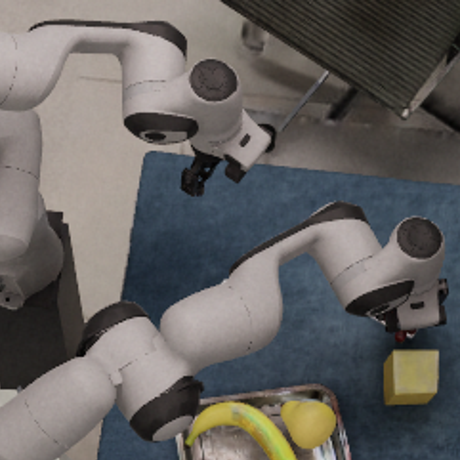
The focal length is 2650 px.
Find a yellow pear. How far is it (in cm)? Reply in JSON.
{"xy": [300, 417], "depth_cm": 421.7}
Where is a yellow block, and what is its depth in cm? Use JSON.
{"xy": [405, 369], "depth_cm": 423.5}
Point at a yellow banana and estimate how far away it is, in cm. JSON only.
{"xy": [266, 436], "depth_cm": 424.9}
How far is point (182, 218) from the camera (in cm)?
441.9
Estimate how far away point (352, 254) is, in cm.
397.7
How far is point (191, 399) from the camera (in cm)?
382.9
